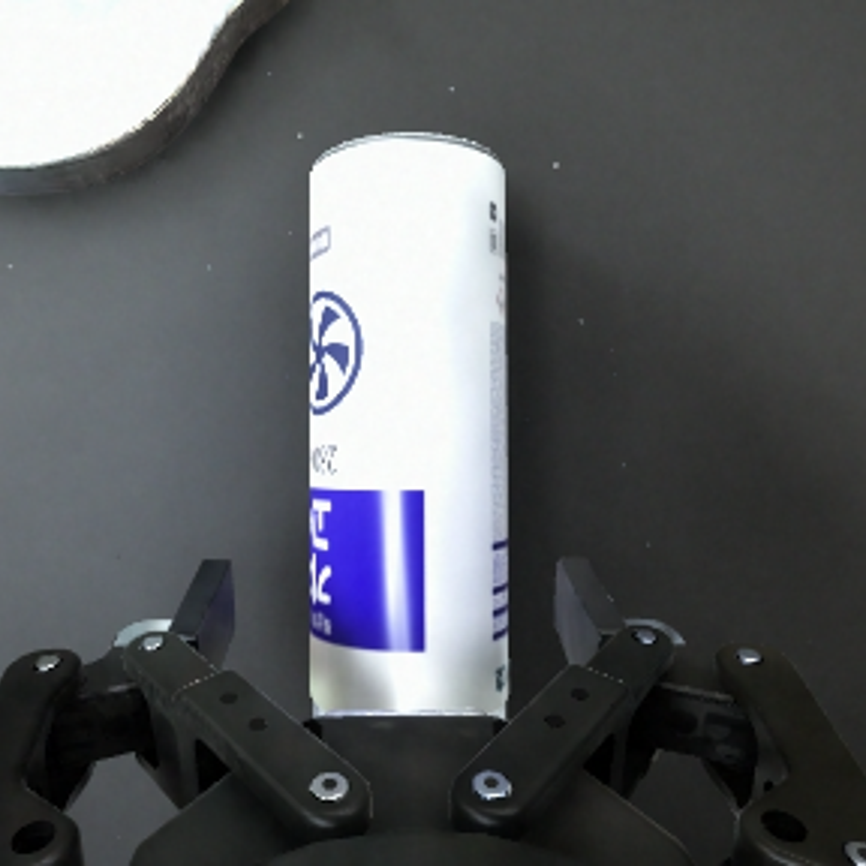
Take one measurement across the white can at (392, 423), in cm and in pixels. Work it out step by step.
Actual span ≈ 5.7 cm
Endpoints: (310, 423), (508, 423)
Span in the image = 508 - 310 = 198 px
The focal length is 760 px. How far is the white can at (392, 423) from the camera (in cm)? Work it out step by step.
Depth = focal length * actual span / span in the image = 760 * 5.7 / 198 = 21.9 cm
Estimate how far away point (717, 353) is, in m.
0.27
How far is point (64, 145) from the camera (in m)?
0.24
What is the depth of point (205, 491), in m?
0.26
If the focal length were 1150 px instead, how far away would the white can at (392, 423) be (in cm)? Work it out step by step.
Depth = focal length * actual span / span in the image = 1150 * 5.7 / 198 = 33.1 cm
